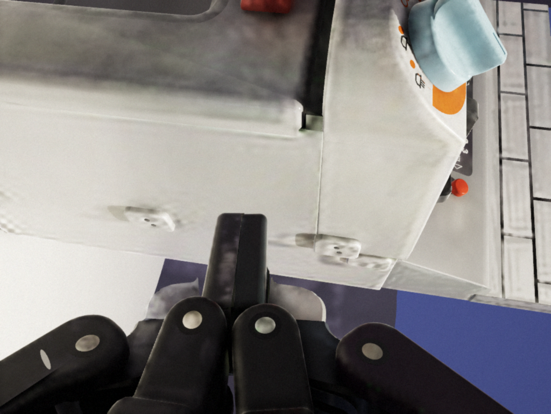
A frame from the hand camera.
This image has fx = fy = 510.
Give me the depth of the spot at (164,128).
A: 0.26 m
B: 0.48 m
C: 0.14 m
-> A: 0.26 m
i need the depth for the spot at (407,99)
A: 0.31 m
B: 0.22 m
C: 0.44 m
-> B: 0.22 m
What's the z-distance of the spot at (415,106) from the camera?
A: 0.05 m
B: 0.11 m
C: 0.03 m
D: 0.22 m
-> D: 0.22 m
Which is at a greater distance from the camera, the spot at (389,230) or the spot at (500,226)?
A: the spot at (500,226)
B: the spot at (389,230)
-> A: the spot at (500,226)
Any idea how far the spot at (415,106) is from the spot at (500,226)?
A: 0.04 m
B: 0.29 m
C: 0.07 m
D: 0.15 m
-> B: 0.29 m
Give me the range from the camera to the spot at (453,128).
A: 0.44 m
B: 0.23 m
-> B: 0.23 m
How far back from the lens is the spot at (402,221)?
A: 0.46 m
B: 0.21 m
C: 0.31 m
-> C: 0.31 m
